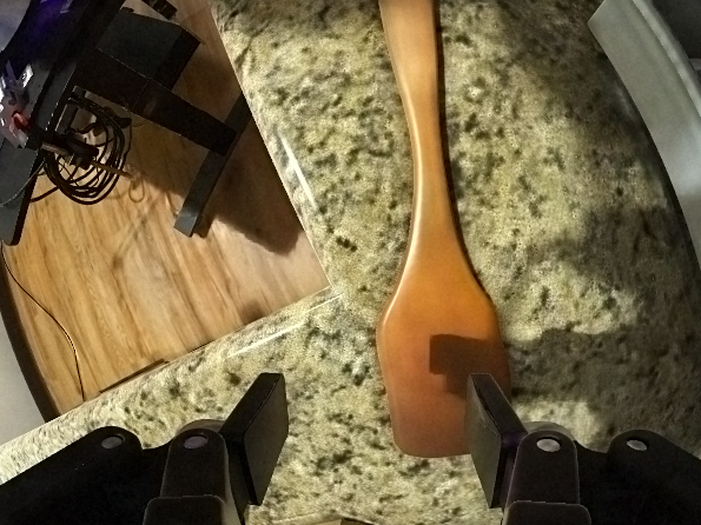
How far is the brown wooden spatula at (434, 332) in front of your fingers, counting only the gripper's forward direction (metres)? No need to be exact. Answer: The brown wooden spatula lies ahead of the gripper tips, along the gripper axis, by 0.08 m.
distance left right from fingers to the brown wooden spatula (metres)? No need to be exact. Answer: Relative to the jaws, the side-to-side position of the brown wooden spatula is 0.03 m to the right.
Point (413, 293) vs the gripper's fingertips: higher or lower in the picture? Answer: Point (413, 293) is higher in the picture.
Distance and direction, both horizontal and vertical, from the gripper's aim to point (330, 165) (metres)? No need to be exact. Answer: You point straight at point (330, 165) after moving 0.03 m to the left and 0.09 m up.
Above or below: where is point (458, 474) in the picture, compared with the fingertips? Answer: Point (458, 474) appears below the fingertips in the picture.
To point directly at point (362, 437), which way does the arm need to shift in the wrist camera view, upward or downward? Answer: Judging by the wrist camera, the tool tip reaches alignment with point (362, 437) by moving down.
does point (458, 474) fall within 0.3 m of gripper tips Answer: Yes
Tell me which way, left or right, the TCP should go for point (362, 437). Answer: From the hand's current position, point (362, 437) is to the left.
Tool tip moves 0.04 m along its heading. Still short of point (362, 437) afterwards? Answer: Yes
